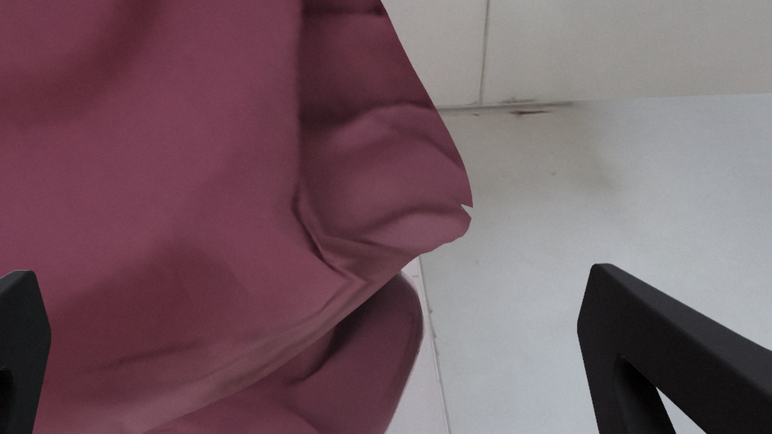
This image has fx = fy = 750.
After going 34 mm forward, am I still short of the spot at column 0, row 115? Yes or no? Yes.
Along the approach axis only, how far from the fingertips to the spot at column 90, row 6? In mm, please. 80 mm.
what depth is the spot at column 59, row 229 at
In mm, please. 207 mm.
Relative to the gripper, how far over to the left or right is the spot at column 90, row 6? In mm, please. 51 mm left.
